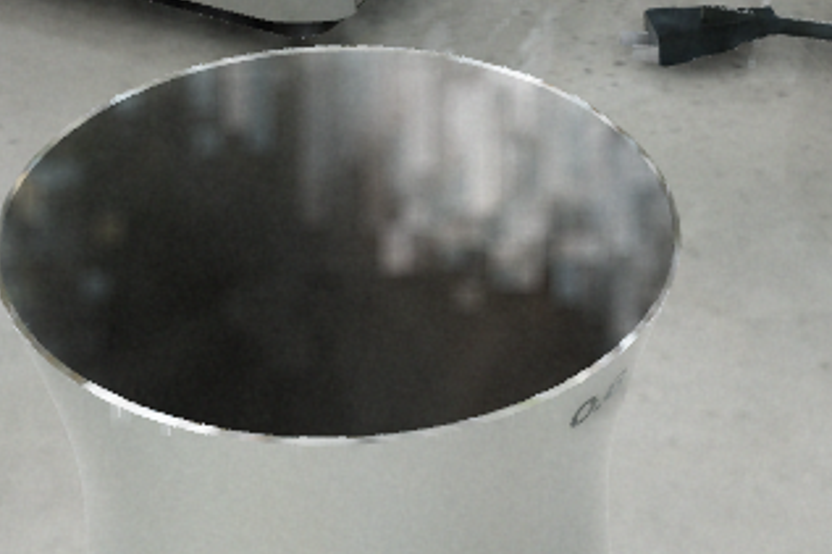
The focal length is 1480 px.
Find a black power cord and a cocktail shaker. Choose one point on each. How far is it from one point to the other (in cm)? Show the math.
Black power cord: at (683, 45), depth ≈ 53.3 cm
Cocktail shaker: at (329, 250), depth ≈ 22.5 cm
Offset across the image ≈ 12.0 cm
Depth offset = 53.3 - 22.5 = 30.8 cm
Distance = √(offset across the image² + depth offset²) = √(12.0² + 30.8²) = 33.1 cm
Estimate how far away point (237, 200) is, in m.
0.216
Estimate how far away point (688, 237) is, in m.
0.451
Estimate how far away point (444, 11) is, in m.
0.572
